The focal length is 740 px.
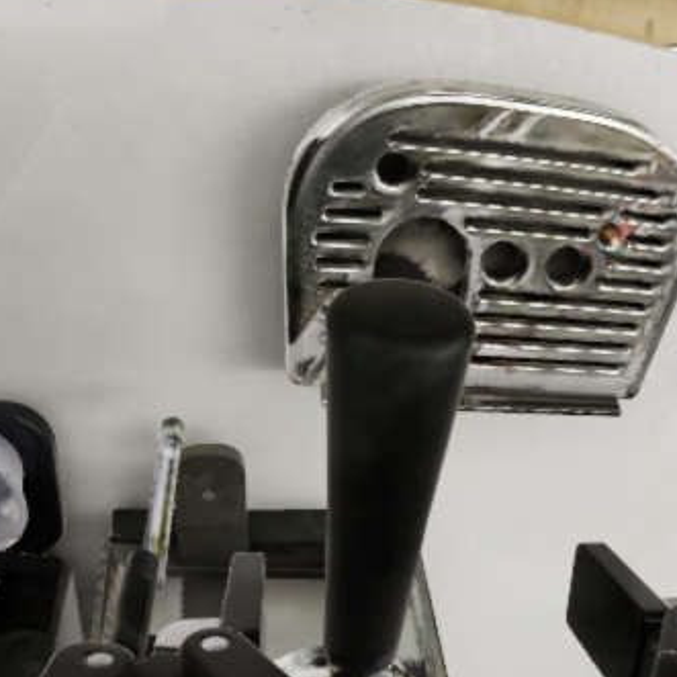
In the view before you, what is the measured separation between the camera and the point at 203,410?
38.8 centimetres

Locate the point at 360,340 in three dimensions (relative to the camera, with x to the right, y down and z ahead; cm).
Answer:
(0.4, 0.0, 14.2)

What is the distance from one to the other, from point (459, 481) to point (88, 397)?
0.717 ft

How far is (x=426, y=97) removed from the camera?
0.273 meters

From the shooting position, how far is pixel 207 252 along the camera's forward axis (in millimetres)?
344

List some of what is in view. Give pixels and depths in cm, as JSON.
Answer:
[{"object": "drip tray grid", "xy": [510, 375], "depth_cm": 34.0}]

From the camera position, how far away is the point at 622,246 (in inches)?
12.27

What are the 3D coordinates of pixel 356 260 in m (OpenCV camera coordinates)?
(0.008, -0.034, 0.319)

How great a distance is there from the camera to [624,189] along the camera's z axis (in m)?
0.312

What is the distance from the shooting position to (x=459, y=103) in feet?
0.899

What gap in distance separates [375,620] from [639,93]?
27.1cm

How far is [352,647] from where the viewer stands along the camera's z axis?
192 mm

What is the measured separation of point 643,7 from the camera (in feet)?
3.554
